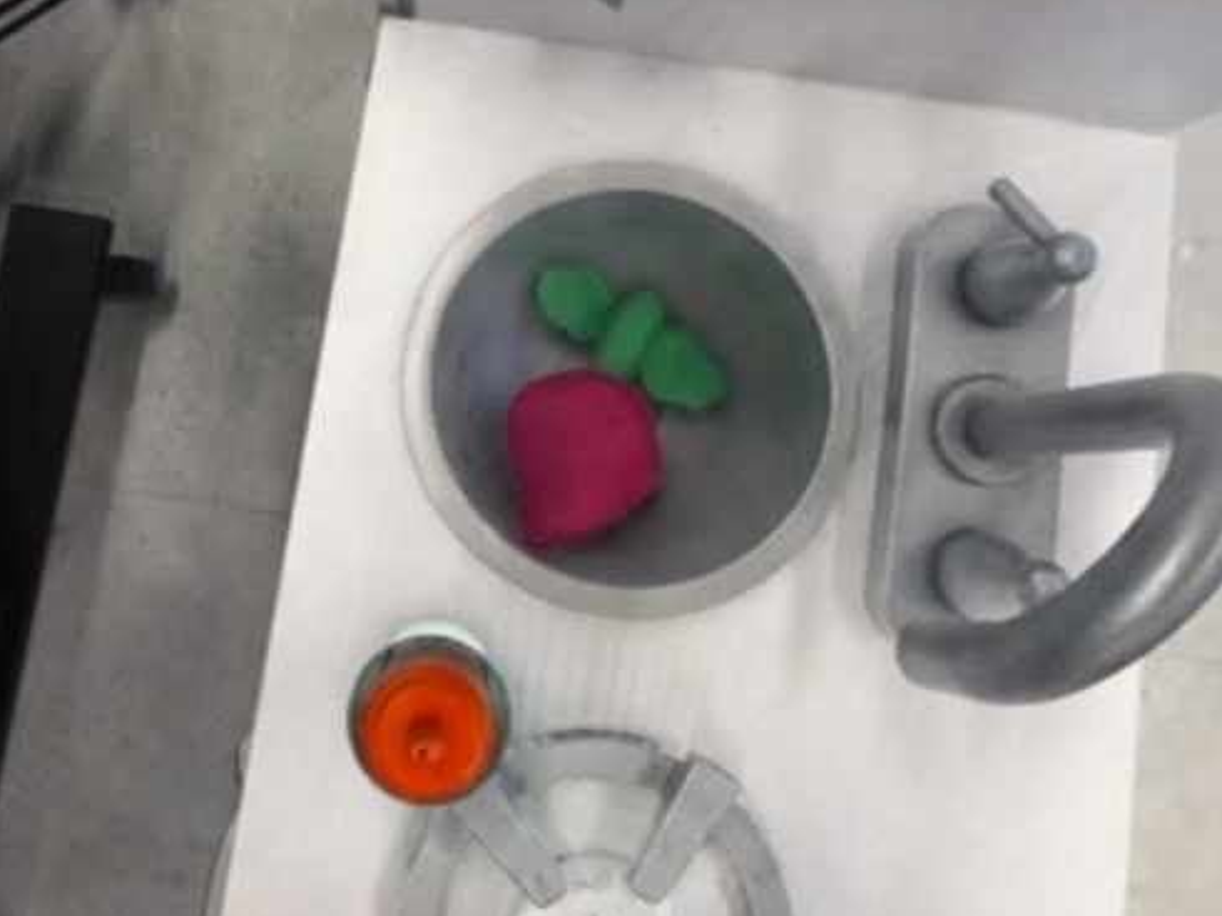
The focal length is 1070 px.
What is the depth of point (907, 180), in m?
0.399
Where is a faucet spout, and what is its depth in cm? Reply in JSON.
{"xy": [1203, 414], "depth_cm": 23.8}
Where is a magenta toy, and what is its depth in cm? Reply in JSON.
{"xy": [611, 469], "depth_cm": 39.4}
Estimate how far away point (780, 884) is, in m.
0.352
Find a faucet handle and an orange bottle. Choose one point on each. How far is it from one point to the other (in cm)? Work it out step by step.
Faucet handle: pixel (1029, 265), depth: about 34.3 cm
Orange bottle: pixel (401, 745), depth: about 27.9 cm
Offset across the image: about 23.5 cm
Depth offset = 34.3 - 27.9 = 6.4 cm
Distance = sqrt(offset across the image^2 + depth offset^2) = sqrt(23.5^2 + 6.4^2) = 24.4 cm
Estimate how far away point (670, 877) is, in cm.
34.0
